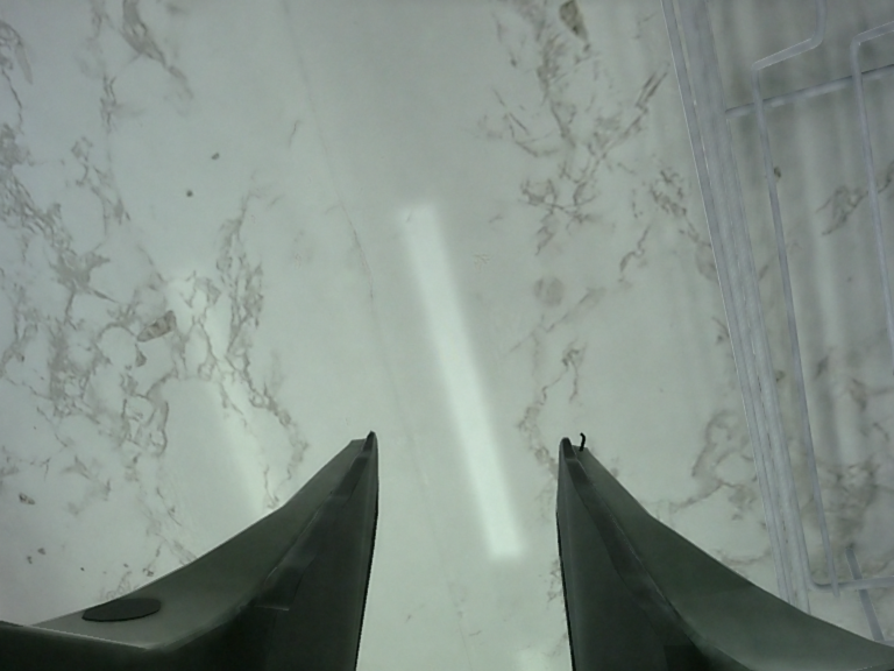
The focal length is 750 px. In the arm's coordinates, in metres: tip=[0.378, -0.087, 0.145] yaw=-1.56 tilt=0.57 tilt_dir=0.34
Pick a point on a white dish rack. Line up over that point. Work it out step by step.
White dish rack: pixel (707, 96)
Going straight down, the gripper lands at: (562, 248)
Error right in the image ~ 0.045 m
Error up in the image ~ 0.061 m
Image right, in the arm's axes = (cos(yaw), sin(yaw)) = (cos(-1.56), sin(-1.56)) = (0.011, -1.000)
Image up, in the arm's axes = (-sin(yaw), cos(yaw)) = (1.000, 0.011)
Move = error right * image right + error up * image up = 0.045 * (0.011, -1.000) + 0.061 * (1.000, 0.011) = (0.061, -0.044) m
New position = tip + move = (0.378, -0.087) + (0.061, -0.044) = (0.439, -0.131) m
Distance to move = sqrt(0.061**2 + (-0.044)**2) = 0.075 m
Lined up before the move (within 0.02 m)? 0.075 >= 0.02, so no
